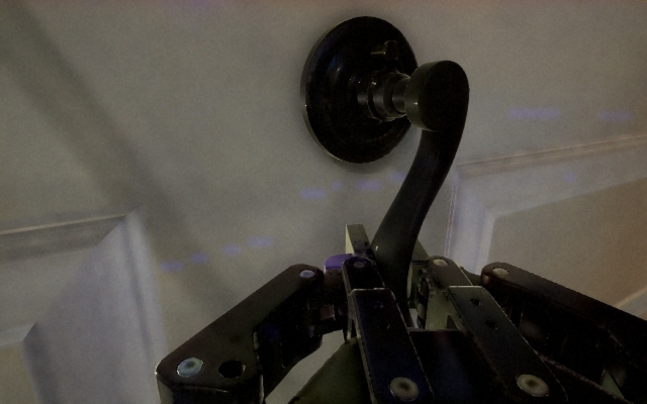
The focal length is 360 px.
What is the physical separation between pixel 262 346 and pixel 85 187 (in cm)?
8.5

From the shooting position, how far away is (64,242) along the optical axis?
13.8 centimetres

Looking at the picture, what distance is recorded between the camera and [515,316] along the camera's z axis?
12.5 cm

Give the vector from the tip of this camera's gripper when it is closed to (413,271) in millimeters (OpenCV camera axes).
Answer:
(8, 6, -37)

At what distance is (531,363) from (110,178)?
0.459 feet

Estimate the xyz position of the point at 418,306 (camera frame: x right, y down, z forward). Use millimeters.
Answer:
(34, 38, 131)

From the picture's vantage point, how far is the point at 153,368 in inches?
6.56

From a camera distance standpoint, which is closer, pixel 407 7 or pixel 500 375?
pixel 500 375

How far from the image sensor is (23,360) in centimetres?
13.5

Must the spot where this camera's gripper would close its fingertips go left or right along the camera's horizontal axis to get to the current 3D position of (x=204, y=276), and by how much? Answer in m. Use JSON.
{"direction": "left", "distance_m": 0.078}

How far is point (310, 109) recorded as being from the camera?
155 millimetres

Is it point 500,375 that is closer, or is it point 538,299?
point 500,375

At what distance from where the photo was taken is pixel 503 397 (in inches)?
2.74

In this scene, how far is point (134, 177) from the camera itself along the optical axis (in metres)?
0.14

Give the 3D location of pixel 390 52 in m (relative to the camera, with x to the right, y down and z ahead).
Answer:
(0.028, -0.062, 0.148)

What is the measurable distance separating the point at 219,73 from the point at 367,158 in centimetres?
7.8

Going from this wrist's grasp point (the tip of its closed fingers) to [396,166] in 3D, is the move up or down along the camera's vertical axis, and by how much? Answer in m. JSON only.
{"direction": "up", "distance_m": 0.040}

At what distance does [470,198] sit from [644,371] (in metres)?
0.18

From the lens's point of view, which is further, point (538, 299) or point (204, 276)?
point (204, 276)

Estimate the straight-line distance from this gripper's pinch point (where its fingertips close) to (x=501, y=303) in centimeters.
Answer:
6.4

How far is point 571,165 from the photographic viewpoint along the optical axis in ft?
1.00

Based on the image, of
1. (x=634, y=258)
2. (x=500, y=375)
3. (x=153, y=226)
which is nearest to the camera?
(x=500, y=375)

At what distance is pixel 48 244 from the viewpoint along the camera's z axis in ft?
0.44

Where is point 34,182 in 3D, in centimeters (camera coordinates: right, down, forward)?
(-9.7, -0.7, 12.1)

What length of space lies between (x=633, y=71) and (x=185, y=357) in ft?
1.24

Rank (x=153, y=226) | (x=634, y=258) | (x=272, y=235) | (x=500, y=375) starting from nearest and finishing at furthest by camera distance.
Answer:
(x=500, y=375), (x=153, y=226), (x=272, y=235), (x=634, y=258)

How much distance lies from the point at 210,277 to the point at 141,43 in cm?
9.7
